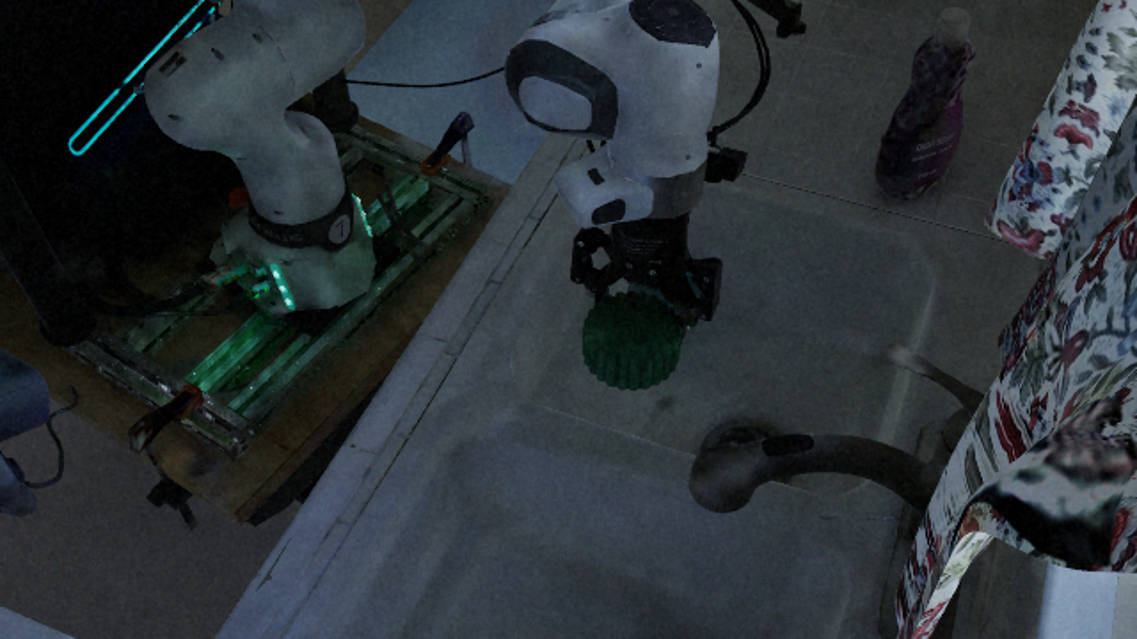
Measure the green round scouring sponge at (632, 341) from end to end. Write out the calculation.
Actual size ≈ 10.2 cm
Edge pixels: (632, 291), (632, 390)
Apparent size = 390 - 291 = 99 px
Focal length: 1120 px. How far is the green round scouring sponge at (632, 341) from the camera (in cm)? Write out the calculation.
Distance = focal length · actual size / apparent size = 1120 · 10.2 / 99 = 115.4 cm
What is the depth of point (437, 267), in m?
1.50
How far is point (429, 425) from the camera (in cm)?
113.8
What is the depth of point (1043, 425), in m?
0.46
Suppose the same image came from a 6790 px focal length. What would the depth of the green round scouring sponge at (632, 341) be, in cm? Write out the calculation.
Distance = focal length · actual size / apparent size = 6790 · 10.2 / 99 = 699.6 cm
